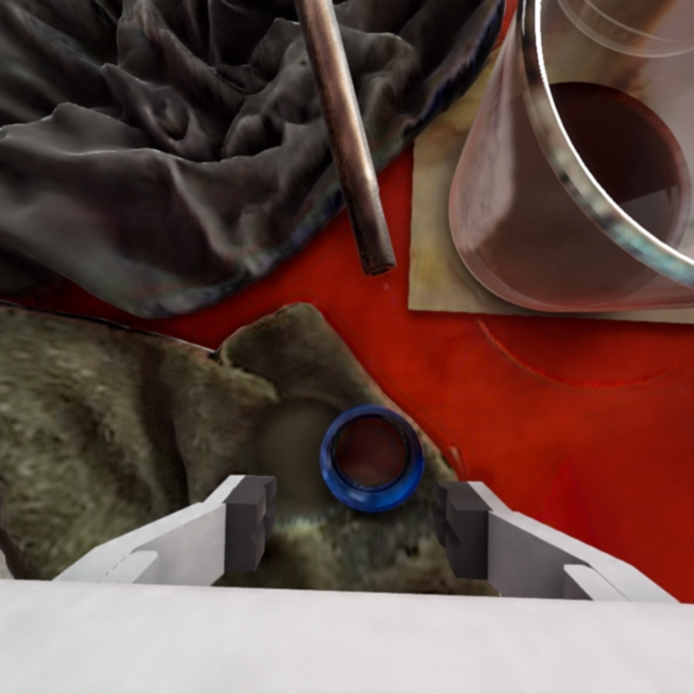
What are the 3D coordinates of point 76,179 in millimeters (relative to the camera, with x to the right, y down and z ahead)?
(-96, -59, 85)

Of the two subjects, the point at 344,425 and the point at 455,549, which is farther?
the point at 344,425

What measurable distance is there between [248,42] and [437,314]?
0.15 meters

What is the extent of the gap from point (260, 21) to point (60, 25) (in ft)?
0.28

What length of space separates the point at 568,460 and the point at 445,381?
66mm

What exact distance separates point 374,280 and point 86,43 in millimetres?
167

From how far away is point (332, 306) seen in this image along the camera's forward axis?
112mm

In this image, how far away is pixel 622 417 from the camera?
0.356ft

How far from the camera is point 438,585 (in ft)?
0.28

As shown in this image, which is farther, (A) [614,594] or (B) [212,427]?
(B) [212,427]

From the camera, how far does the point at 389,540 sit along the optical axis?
92mm

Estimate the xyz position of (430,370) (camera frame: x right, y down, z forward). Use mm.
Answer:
(38, 11, 111)

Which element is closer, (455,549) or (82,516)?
(455,549)

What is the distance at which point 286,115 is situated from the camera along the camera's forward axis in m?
0.10

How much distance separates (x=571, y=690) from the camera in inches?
0.88

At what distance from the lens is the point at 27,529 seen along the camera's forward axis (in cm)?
8.7

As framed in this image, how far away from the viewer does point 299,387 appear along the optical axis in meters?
0.10
